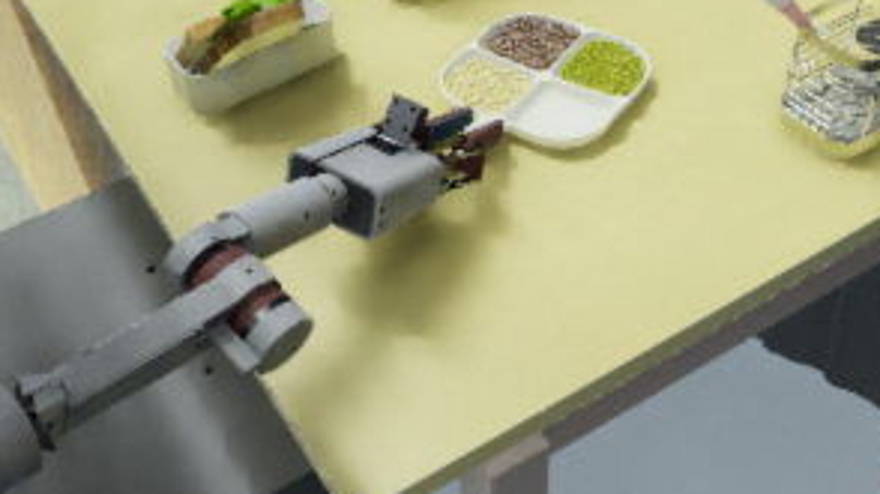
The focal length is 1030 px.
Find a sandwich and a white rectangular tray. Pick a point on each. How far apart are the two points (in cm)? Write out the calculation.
Sandwich: at (222, 43), depth: about 88.1 cm
White rectangular tray: at (276, 64), depth: about 97.3 cm
Gap across the image: about 3.8 cm
Depth gap = 97.3 - 88.1 = 9.2 cm
Straight-line distance = sqrt(gap across the image^2 + depth gap^2) = sqrt(3.8^2 + 9.2^2) = 10.0 cm
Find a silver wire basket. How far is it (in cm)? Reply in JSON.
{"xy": [818, 121], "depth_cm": 83.5}
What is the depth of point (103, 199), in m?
1.407
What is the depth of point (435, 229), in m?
0.836
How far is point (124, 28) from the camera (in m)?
1.091
